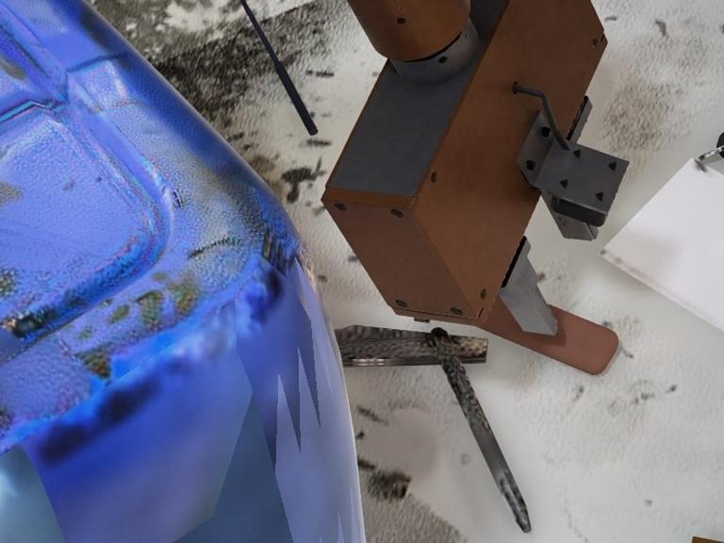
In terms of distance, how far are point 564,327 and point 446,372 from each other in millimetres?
58

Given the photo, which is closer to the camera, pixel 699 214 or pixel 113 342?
pixel 113 342

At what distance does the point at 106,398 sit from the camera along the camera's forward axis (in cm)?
72.9

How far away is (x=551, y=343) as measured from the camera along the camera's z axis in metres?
1.147

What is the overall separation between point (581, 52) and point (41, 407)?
0.429m

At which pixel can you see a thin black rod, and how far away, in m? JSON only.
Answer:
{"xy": [280, 68], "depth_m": 1.266}

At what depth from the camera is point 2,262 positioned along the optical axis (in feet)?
2.482

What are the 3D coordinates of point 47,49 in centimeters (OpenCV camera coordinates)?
(-10.1, -7.1, 80.4)

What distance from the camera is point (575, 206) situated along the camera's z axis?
3.481ft

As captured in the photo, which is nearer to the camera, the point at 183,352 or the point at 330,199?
the point at 183,352

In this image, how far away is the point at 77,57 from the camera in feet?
2.631

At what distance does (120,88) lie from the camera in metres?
0.793

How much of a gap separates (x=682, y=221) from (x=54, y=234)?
0.505 metres

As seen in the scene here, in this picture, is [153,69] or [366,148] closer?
[153,69]

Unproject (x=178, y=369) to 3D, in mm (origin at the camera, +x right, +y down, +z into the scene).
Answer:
(-54, 29, 738)

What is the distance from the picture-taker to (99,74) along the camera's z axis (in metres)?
0.797

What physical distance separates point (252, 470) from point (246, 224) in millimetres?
82

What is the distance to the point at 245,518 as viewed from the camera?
2.624 feet
